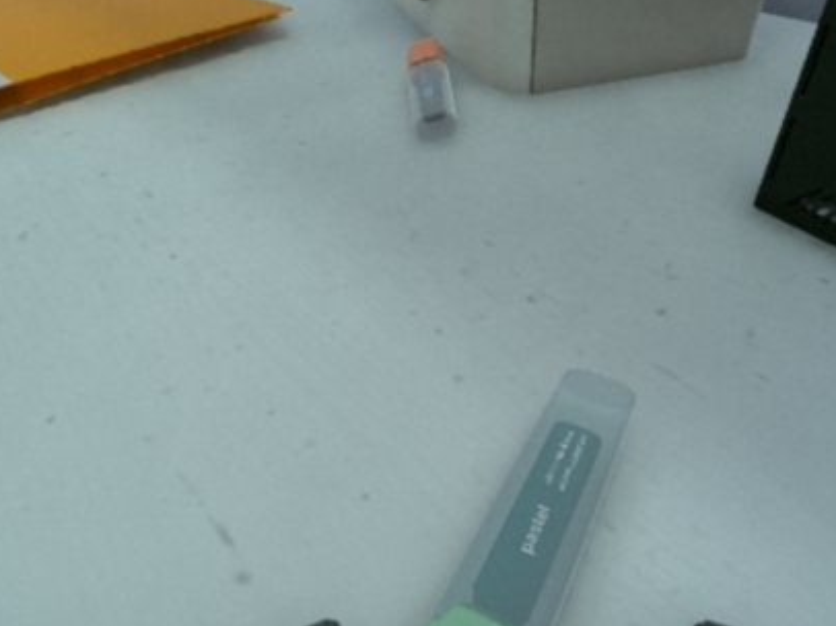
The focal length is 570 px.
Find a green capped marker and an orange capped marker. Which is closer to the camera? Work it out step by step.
Green capped marker: pixel (499, 563), depth: about 12.6 cm
Orange capped marker: pixel (437, 101), depth: about 31.1 cm
Comparison: 12.6 < 31.1
Closer: green capped marker
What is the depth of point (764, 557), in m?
0.144
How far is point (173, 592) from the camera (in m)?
0.140
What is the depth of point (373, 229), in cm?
25.4
